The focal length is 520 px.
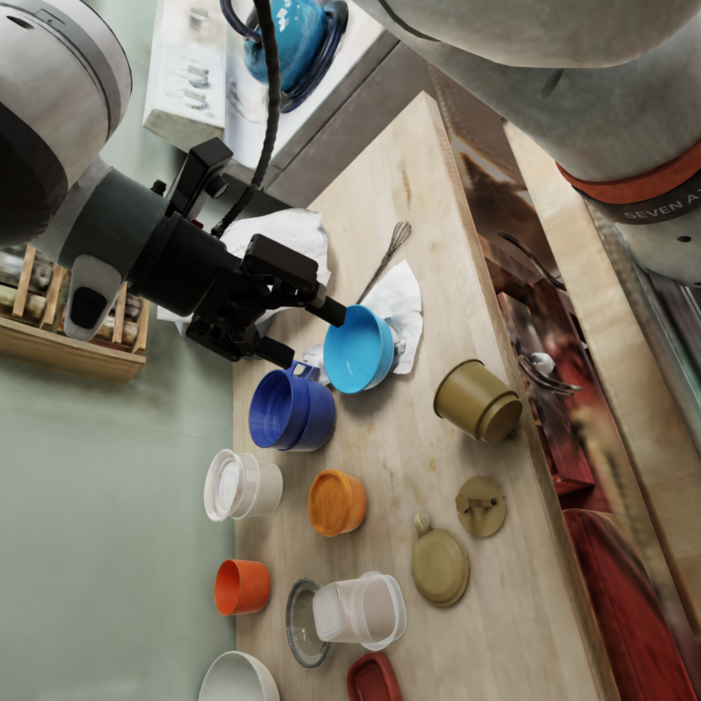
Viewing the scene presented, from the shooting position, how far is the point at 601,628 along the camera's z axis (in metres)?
0.622

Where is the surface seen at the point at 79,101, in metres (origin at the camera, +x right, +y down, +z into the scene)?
(-0.154, -0.142, 0.295)

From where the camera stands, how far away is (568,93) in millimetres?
285

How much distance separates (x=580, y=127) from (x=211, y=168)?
0.938 ft

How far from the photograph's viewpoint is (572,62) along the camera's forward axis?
0.181 metres

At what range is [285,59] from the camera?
101.4 centimetres

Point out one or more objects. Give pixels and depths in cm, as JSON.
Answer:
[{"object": "light blue bowl", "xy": [359, 357], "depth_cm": 69.9}, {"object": "dark blue cup", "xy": [318, 395], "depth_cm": 70.4}, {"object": "olive brown cup", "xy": [468, 405], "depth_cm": 48.0}, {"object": "translucent container", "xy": [367, 611], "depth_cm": 52.2}]

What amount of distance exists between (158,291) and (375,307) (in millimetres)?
349

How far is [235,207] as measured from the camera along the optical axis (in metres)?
0.562

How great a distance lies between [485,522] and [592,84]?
0.383 meters

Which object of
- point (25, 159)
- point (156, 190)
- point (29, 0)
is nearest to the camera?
point (25, 159)

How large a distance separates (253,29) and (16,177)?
93.7 centimetres

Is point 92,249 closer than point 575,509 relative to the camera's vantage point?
Yes

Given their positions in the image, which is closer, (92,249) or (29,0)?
(29,0)

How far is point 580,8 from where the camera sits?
0.158 metres

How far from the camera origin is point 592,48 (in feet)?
0.564

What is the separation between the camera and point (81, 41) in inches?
11.89

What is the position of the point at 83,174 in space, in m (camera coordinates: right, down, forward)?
(-0.189, -0.124, 0.367)
